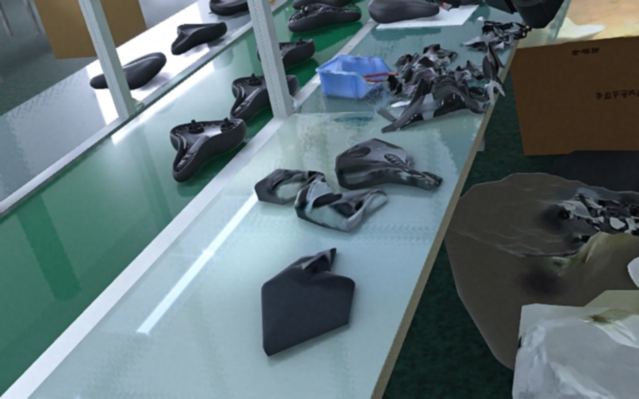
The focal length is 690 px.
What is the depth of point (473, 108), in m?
1.594
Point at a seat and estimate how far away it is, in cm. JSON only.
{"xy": [210, 143], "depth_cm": 163.4}
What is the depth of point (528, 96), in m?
2.641
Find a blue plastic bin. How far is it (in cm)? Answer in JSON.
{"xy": [339, 84], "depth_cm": 183.4}
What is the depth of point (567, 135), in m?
2.812
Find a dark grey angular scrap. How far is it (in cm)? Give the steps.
Pixel: (328, 301)
Opposite edges: (261, 316), (351, 279)
Size in the image = sqrt((351 - 261)**2 + (316 - 279)**2) = 97 px
True size ~ 15.7 cm
Distance from the camera = focal length * true size / size in the image = 690 * 15.7 / 97 = 111.7 cm
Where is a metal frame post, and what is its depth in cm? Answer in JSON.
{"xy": [279, 76], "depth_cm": 175.1}
